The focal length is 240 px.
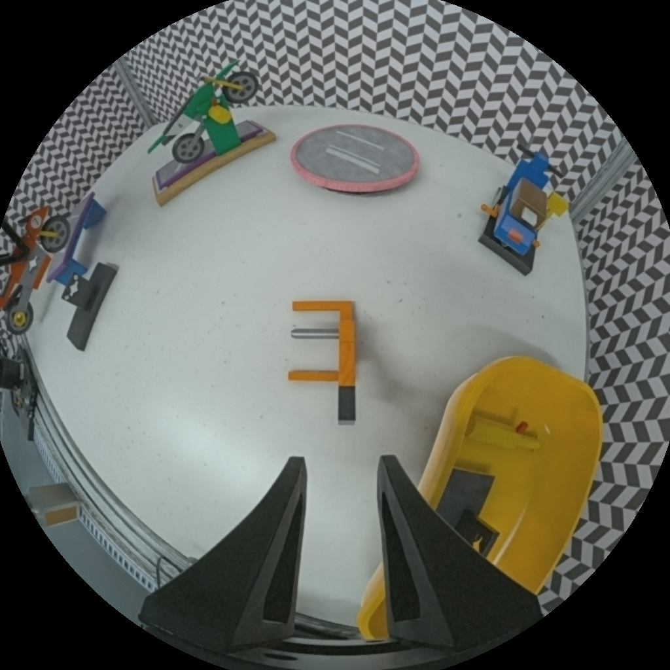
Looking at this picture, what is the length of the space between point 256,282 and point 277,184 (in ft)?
0.46

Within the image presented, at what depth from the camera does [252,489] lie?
165 mm

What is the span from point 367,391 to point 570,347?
0.814 ft

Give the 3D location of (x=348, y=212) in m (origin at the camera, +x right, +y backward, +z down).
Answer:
(0.014, -0.234, -0.130)

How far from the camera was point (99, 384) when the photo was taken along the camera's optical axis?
0.19 meters

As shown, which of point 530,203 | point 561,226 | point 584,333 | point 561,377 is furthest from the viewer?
point 561,226

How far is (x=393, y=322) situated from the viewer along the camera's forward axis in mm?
200

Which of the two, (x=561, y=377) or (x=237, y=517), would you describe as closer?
(x=561, y=377)

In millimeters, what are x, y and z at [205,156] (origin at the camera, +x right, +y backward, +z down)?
(-193, -254, -266)

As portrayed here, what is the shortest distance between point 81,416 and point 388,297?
40.8 cm

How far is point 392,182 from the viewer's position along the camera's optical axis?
0.707 feet

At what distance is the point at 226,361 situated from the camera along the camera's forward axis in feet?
0.64

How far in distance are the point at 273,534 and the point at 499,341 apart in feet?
0.75

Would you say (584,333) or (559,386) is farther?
(584,333)

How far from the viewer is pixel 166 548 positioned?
141mm

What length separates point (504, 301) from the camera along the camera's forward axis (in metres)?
0.20

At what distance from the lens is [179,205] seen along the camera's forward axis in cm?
25.5
